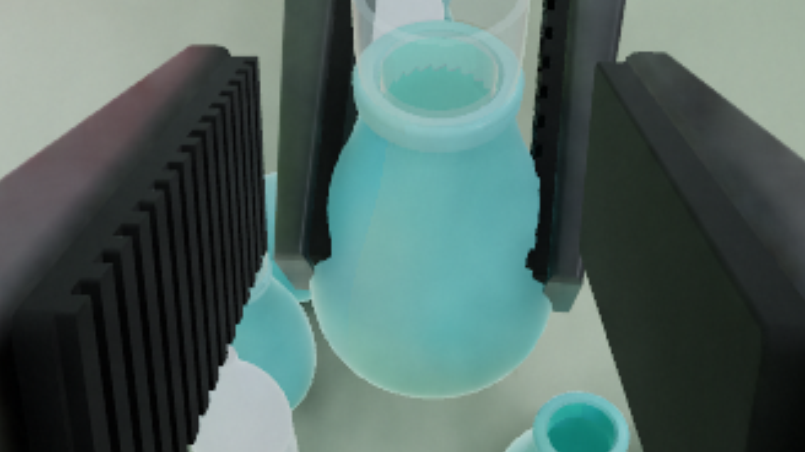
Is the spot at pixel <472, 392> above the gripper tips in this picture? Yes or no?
No

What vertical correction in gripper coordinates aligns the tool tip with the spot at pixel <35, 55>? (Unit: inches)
1.8 in down

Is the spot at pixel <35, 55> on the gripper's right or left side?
Left

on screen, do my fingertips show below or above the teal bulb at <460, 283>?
Above

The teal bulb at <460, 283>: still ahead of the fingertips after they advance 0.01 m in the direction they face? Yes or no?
Yes

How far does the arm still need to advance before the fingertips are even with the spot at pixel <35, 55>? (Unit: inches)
10.7 in

